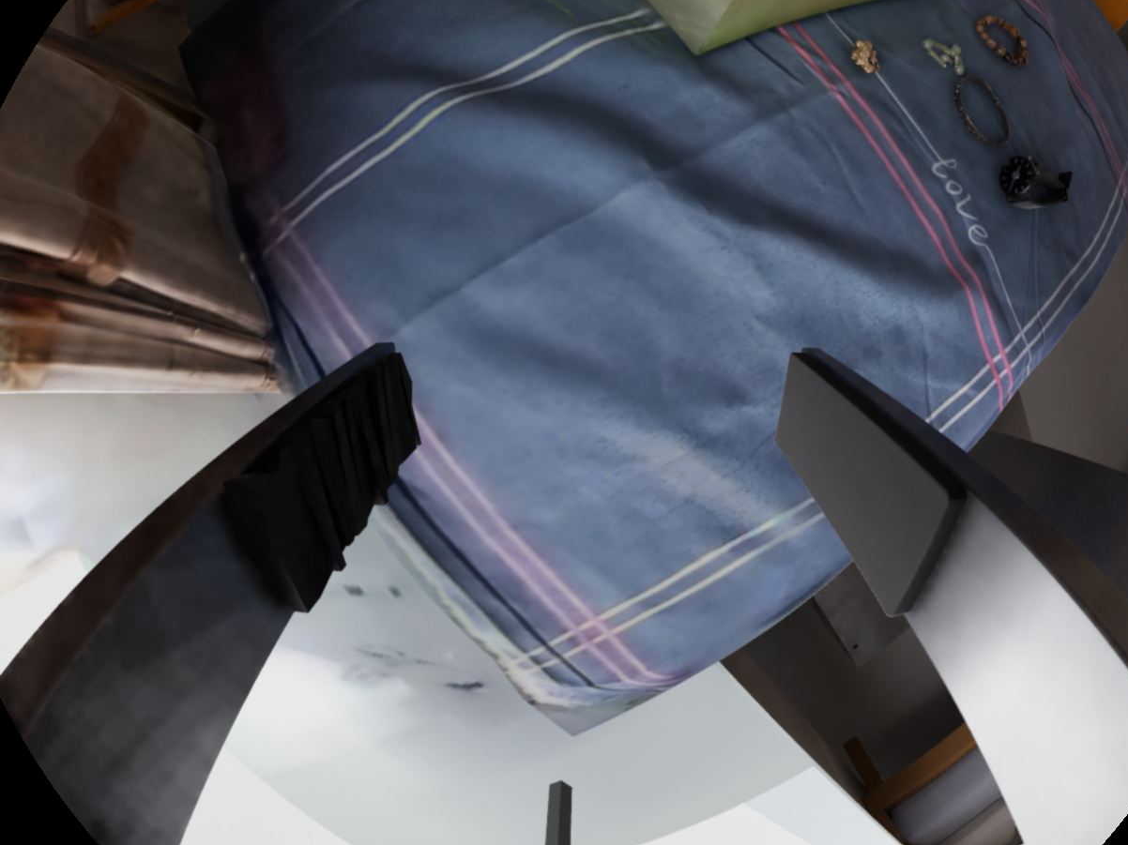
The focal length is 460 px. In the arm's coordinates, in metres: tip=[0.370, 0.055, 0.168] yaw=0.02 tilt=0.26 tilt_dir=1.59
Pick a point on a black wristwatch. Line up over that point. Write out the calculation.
Black wristwatch: at (1023, 168)
Spot straight below the gripper: (593, 352)
Offset right in the image ≈ 0.302 m
Offset up in the image ≈ 0.150 m
Image right, in the arm's axes = (cos(yaw), sin(yaw)) = (cos(0.02), sin(0.02)) = (1.000, 0.020)
Image up, in the arm's axes = (-sin(yaw), cos(yaw)) = (-0.020, 1.000)
Move = offset right * image right + offset up * image up = 0.302 * (1.000, 0.020) + 0.150 * (-0.020, 1.000) = (0.299, 0.156) m
New position = tip + move = (0.370, 0.055) + (0.299, 0.156) = (0.669, 0.211) m
Length of the move = sqrt(0.299^2 + 0.156^2) = 0.337 m
Lined up before moving (within 0.02 m)? 0.337 >= 0.02, so no
